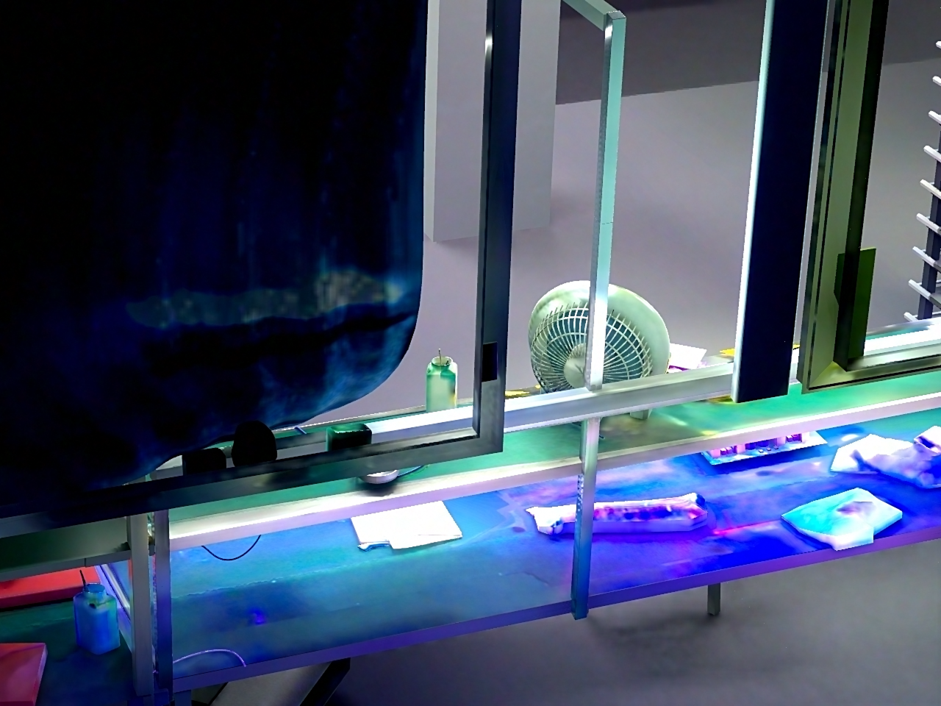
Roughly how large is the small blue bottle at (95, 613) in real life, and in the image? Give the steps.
Real size ≈ 12.5 cm
Edges: (93, 583), (99, 654)
Apparent size = √((99 − 93)² + (654 − 583)²) = 71 px
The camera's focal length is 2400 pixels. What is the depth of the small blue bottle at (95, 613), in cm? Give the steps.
Depth = focal length × real size / apparent size = 2400 × 12.5 / 71 = 422.5 cm
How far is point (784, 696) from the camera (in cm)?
541.8
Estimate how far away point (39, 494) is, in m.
3.77
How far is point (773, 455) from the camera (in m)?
4.89
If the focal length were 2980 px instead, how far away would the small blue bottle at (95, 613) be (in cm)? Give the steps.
Depth = focal length × real size / apparent size = 2980 × 12.5 / 71 = 524.6 cm
